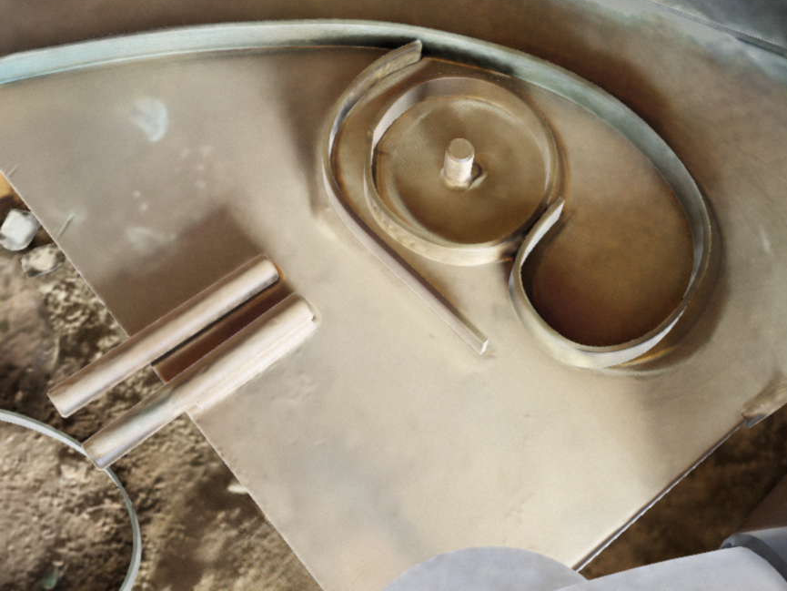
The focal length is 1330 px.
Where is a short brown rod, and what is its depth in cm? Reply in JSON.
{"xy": [92, 374], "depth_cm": 63.5}
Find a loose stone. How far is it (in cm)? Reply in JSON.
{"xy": [15, 229], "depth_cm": 107.0}
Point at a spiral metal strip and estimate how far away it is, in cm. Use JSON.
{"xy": [420, 92], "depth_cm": 72.0}
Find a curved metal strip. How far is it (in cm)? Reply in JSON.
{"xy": [54, 61], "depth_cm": 70.8}
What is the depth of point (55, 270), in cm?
106.9
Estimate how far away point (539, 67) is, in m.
0.724
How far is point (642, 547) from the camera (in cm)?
102.9
